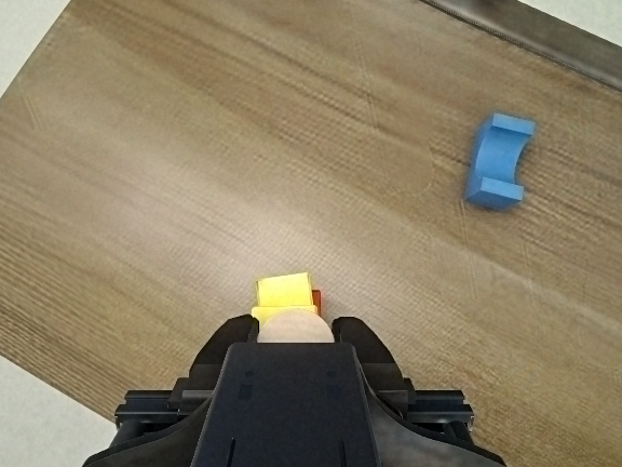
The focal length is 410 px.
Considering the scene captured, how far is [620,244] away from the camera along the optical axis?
12.39 inches

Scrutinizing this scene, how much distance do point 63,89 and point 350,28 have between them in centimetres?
24.2

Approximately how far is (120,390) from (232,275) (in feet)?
0.373

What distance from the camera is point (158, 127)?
0.324m

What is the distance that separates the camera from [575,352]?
11.82 inches

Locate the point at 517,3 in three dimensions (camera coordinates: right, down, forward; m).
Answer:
(0.173, -0.192, 0.346)

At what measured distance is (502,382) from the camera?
0.295 m

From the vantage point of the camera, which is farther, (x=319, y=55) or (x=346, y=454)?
(x=319, y=55)

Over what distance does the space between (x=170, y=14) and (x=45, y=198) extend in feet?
0.599

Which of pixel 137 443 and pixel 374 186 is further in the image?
pixel 374 186

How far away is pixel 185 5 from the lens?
344 millimetres

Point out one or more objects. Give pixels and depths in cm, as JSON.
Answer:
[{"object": "blue arch", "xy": [490, 167], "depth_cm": 31.1}]

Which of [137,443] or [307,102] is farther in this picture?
[307,102]

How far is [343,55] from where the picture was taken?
33.8 centimetres

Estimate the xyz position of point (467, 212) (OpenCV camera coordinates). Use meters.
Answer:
(0.120, -0.016, 0.317)

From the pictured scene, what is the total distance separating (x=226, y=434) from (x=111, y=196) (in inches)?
11.53

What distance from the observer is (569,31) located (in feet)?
1.121

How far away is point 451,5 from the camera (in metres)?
0.344
